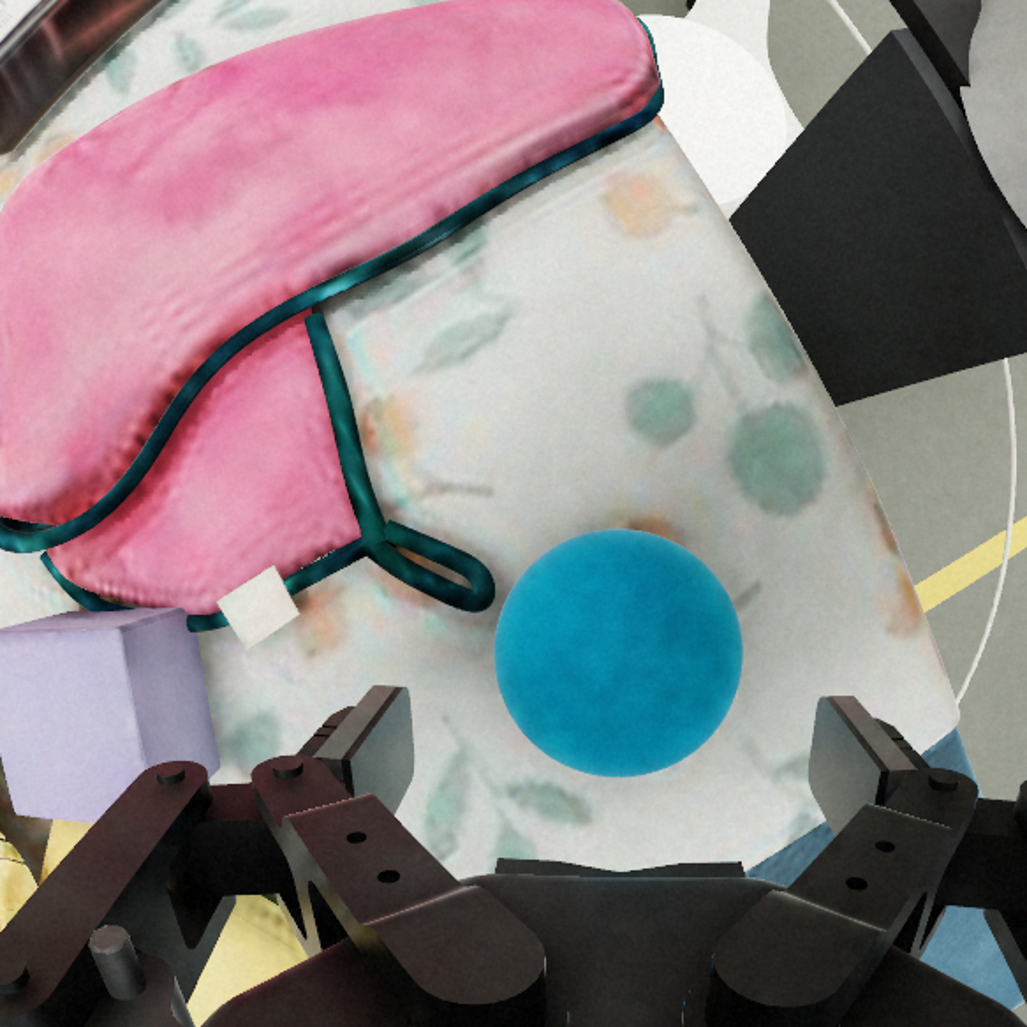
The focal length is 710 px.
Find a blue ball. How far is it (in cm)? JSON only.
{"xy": [652, 672], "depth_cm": 14.5}
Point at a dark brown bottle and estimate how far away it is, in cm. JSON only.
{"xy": [13, 57], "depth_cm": 12.4}
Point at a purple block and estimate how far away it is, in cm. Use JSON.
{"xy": [67, 666], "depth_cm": 13.9}
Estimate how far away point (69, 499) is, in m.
0.15
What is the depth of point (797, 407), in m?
0.21
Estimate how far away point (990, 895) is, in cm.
9.3
